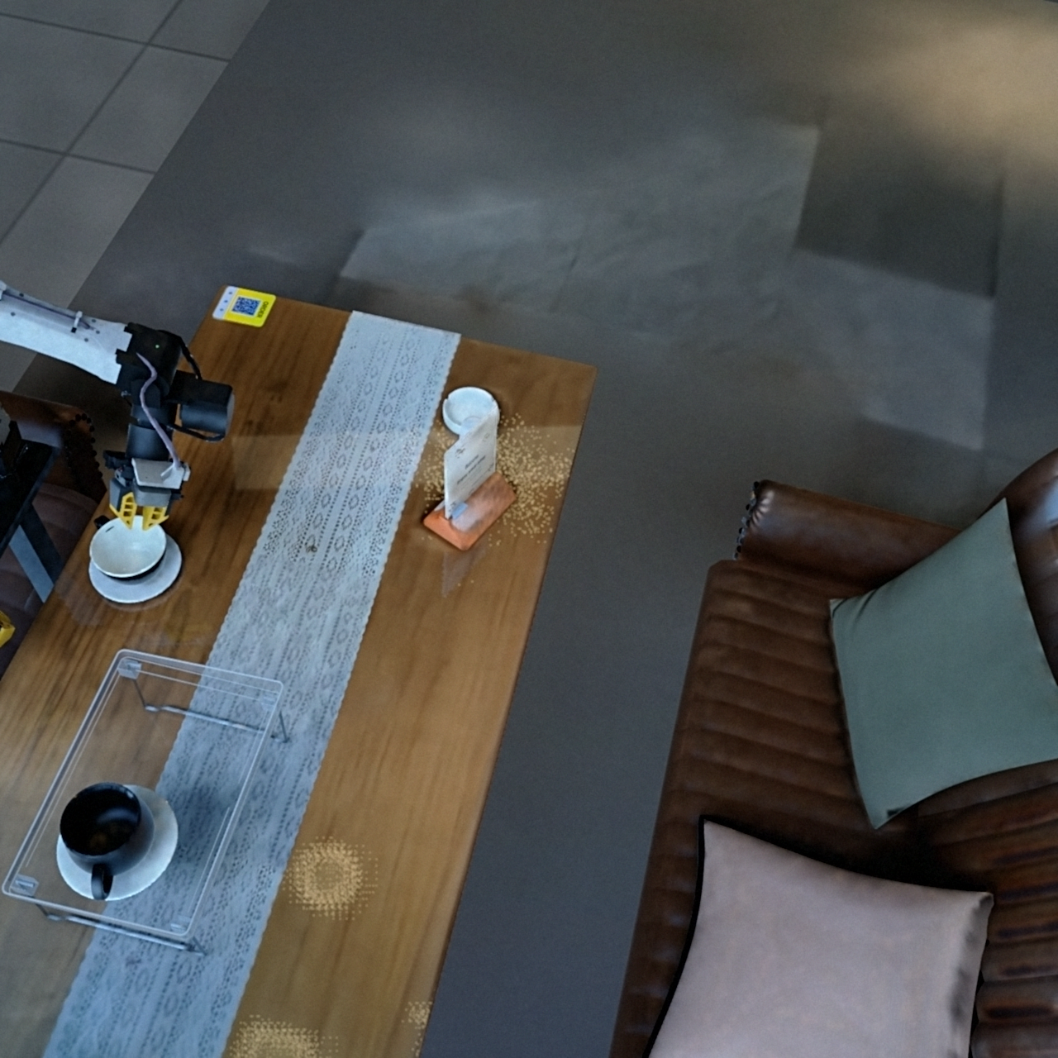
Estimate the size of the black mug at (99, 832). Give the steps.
Real size ≈ 10.1 cm
Edges: (68, 803), (135, 866)
Size in pixels = √((135 - 68)² + (866 - 803)²) = 92 px
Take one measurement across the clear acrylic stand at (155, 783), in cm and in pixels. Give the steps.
Real size ≈ 32.5 cm
Edges: (101, 928), (201, 664)
Size in pixels = √((201 - 101)² + (928 - 664)²) = 282 px
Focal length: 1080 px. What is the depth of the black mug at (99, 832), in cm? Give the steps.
Distance = focal length · real size / size in pixels = 1080 · 10.1 / 92 = 118.6 cm
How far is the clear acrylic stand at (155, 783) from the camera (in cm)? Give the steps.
Distance = focal length · real size / size in pixels = 1080 · 32.5 / 282 = 124.5 cm
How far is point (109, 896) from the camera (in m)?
1.196
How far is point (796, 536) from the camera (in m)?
2.013
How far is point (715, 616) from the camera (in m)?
2.020
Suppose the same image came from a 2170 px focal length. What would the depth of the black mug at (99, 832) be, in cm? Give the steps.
Distance = focal length · real size / size in pixels = 2170 · 10.1 / 92 = 238.2 cm
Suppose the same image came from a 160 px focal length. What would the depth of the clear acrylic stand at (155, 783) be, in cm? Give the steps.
Distance = focal length · real size / size in pixels = 160 · 32.5 / 282 = 18.4 cm
